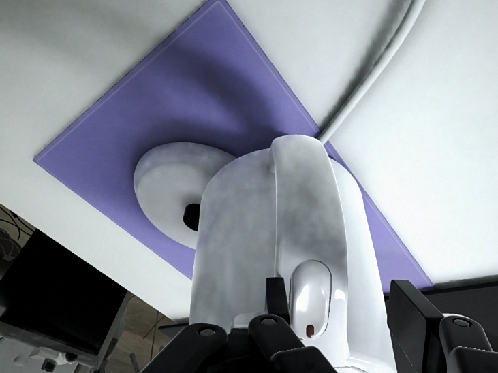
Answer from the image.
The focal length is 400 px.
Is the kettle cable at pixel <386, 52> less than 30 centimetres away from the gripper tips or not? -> Yep
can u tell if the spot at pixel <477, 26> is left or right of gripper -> Right
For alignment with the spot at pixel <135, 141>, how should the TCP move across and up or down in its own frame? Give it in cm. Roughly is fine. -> 13 centimetres to the left, 6 centimetres up
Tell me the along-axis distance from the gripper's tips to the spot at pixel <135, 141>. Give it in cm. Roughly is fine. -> 19 centimetres
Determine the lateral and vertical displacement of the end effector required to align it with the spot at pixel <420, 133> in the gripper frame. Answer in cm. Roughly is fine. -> 8 centimetres to the right, 6 centimetres up
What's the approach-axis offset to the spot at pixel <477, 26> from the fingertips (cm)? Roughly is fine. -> 8 centimetres
